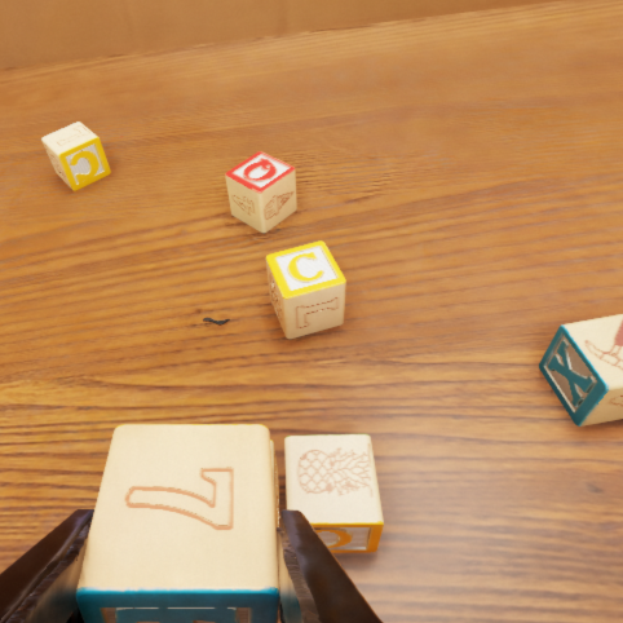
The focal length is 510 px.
the yellow topped block near x=295, y=273 forward separation from the fingertips along the gripper's axis: 149 millimetres
horizontal and vertical fingertip correction for the red topped block near x=251, y=181: 16 millimetres to the right, 32 millimetres up
tool tip to the hammer alphabet block near x=608, y=374: 166 millimetres
sideways alignment to the yellow topped block near x=295, y=273: 34 millimetres to the right
